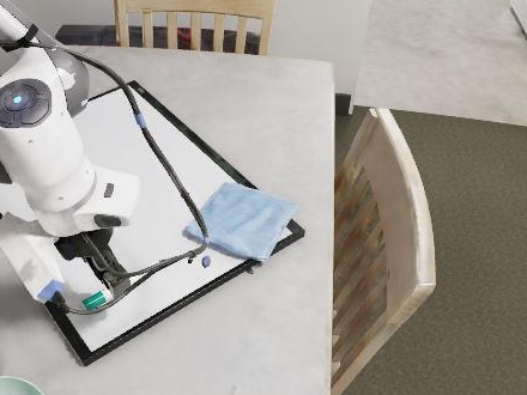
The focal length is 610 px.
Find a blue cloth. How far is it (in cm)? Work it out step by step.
Position in the image: (238, 231)
Edges: (203, 205), (281, 235)
Apparent span = sqrt((281 - 203)**2 + (235 - 205)**2) = 84 px
Physical span ~ 14.5 cm
Depth = focal length * physical span / apparent span = 610 * 14.5 / 84 = 105.3 cm
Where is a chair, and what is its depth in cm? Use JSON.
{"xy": [376, 147], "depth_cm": 109.9}
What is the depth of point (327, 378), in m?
0.870
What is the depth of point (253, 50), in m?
2.177
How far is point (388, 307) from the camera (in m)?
0.919
